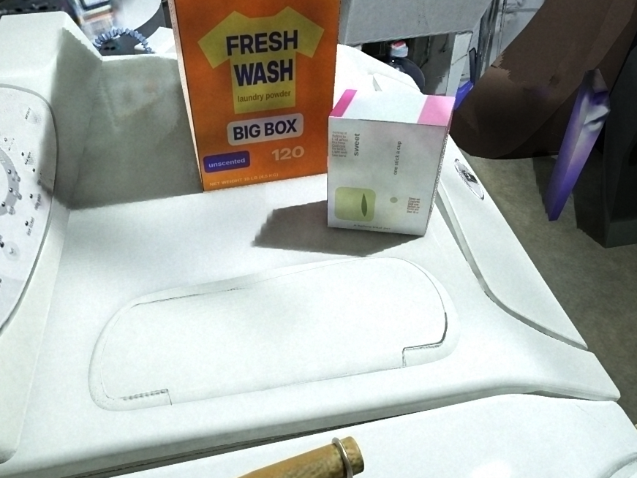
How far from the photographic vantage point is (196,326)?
460mm

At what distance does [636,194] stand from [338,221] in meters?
1.509

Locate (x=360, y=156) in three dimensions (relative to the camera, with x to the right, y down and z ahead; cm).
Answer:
(4.1, -8.1, 49.1)

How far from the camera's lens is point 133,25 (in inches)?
39.24

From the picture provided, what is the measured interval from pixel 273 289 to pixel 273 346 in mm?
62

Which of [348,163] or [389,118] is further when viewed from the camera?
[348,163]

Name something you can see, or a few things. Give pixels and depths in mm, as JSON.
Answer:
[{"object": "washing machine lid", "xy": [259, 351], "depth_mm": 445}]

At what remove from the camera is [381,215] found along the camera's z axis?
54.4 centimetres

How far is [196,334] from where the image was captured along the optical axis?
1.492 ft

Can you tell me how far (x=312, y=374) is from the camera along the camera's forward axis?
43.5 cm

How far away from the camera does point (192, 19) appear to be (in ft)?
1.491

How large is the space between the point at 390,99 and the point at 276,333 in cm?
24.8

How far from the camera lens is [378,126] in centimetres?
46.6

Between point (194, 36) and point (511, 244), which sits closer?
point (194, 36)

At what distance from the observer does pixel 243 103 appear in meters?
0.529

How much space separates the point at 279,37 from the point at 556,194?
164.7cm

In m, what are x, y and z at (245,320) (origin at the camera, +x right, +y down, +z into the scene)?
(-0.067, 0.075, 0.466)

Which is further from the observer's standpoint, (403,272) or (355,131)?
(403,272)
